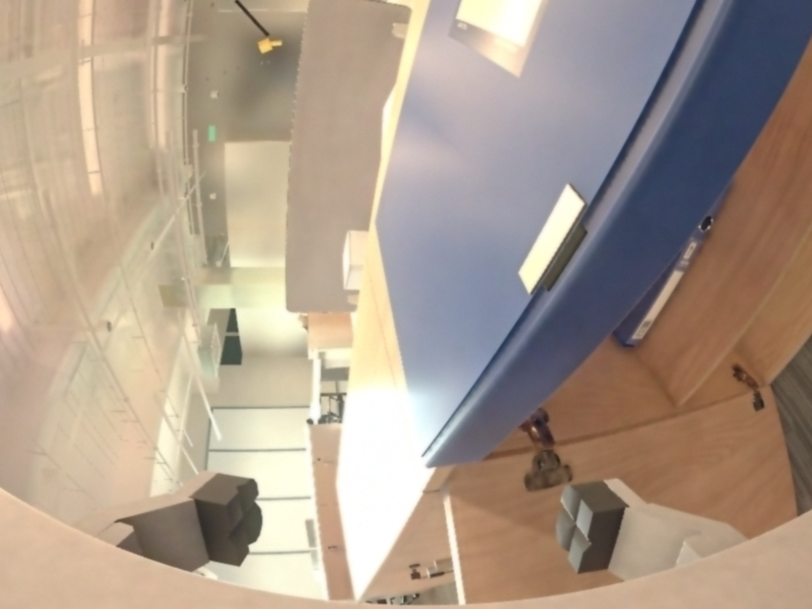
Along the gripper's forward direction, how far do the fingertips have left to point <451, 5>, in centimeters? ~9.0 cm
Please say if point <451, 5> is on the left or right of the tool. Right
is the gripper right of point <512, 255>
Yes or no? No
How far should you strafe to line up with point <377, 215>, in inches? Left 1.3 in
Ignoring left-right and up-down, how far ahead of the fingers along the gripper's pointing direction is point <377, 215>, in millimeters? ~260 mm
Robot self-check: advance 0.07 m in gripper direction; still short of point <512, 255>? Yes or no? No
